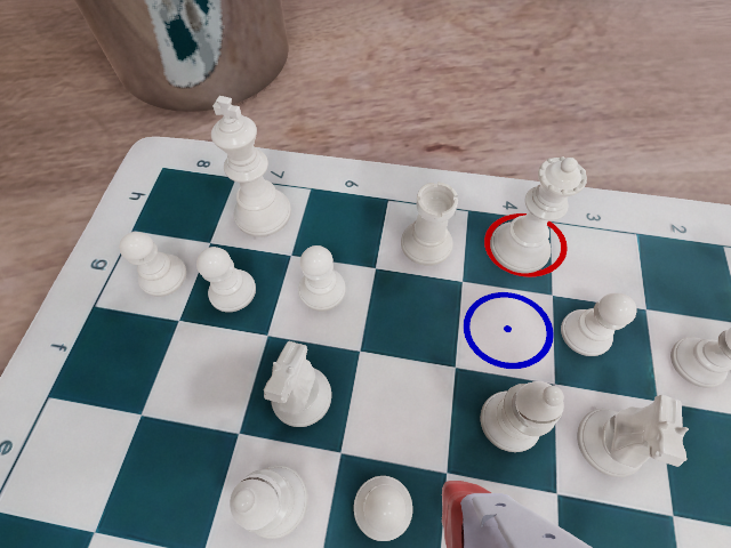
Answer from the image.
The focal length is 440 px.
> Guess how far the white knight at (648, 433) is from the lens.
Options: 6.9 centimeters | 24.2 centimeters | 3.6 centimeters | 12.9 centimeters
12.9 centimeters
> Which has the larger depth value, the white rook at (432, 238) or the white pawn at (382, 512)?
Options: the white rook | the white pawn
the white rook
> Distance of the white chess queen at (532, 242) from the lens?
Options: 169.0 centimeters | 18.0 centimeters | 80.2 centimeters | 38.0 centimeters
18.0 centimeters
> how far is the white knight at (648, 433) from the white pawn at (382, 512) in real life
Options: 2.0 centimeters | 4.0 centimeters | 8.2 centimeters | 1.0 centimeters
8.2 centimeters
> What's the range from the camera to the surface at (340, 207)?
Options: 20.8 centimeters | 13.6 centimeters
20.8 centimeters
